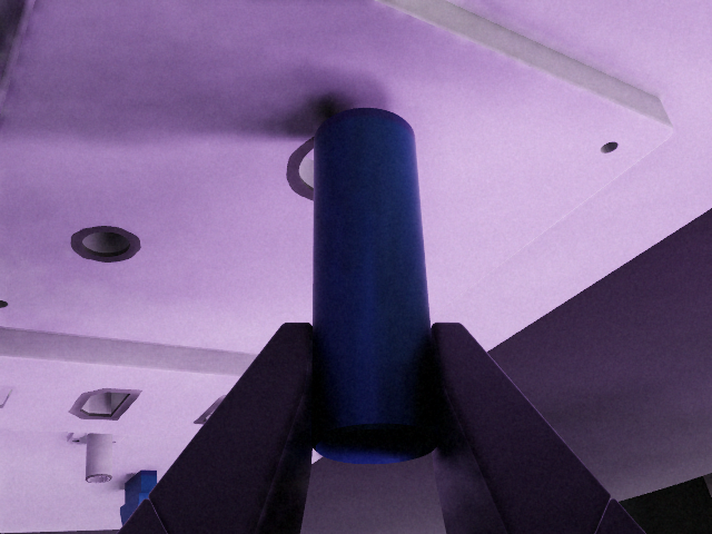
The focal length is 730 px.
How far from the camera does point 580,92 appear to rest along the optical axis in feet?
0.409

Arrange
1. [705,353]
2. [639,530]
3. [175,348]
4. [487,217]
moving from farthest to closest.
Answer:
[705,353] → [175,348] → [487,217] → [639,530]

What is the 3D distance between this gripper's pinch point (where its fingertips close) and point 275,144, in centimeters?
4.2

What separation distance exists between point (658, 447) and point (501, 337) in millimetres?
252

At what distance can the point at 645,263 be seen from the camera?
0.214m

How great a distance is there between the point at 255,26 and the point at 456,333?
50mm

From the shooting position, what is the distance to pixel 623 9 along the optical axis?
0.122m

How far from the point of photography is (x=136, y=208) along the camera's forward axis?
0.133 metres

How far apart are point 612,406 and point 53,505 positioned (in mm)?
252

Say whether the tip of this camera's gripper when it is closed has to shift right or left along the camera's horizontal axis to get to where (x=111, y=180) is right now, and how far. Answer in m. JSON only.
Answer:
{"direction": "left", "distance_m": 0.045}

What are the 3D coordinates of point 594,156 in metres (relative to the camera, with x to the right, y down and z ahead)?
(0.046, -0.021, 0.141)

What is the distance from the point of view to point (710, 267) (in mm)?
223

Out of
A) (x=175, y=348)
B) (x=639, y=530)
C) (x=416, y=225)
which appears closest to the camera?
(x=639, y=530)

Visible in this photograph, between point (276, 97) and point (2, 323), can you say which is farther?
point (2, 323)

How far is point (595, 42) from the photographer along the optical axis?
127mm

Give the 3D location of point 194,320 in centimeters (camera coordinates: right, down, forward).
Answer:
(-3.8, 1.3, 17.3)

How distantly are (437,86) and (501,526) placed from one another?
0.244 feet

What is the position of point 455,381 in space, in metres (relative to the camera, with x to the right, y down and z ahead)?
(0.011, 0.013, 0.084)

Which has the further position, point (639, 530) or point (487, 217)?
point (487, 217)

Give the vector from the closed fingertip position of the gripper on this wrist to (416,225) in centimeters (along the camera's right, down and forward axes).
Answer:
(0.5, -1.6, 0.2)

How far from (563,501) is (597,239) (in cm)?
13.3

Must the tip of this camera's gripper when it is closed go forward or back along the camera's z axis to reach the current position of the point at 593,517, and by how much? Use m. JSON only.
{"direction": "back", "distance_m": 0.037}

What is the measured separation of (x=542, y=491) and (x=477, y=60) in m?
0.071

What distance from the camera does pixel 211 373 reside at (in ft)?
0.665

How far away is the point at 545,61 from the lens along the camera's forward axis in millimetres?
121

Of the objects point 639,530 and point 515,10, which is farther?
point 515,10

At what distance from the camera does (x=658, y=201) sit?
0.177m
